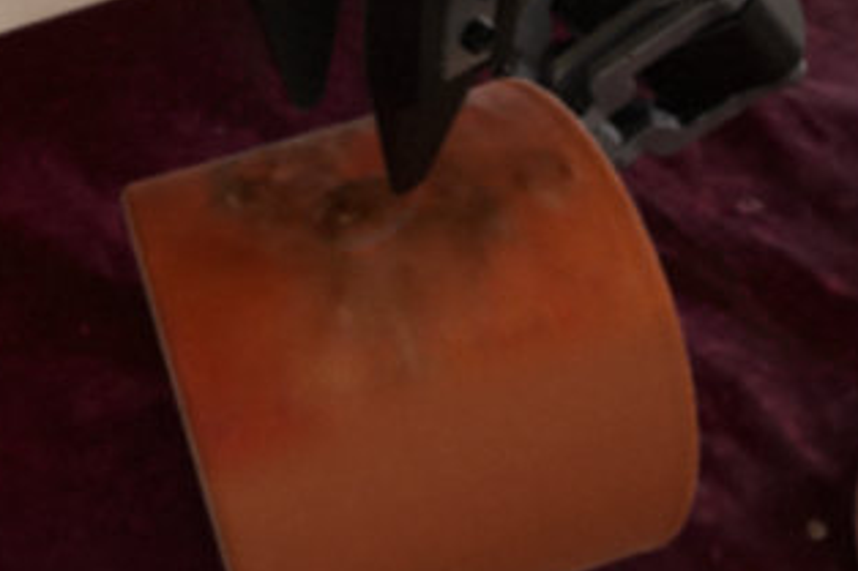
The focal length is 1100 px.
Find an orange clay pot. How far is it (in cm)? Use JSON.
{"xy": [476, 435], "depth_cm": 20.8}
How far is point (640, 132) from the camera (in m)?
0.286
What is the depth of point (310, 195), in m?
0.223
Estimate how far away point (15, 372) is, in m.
0.330
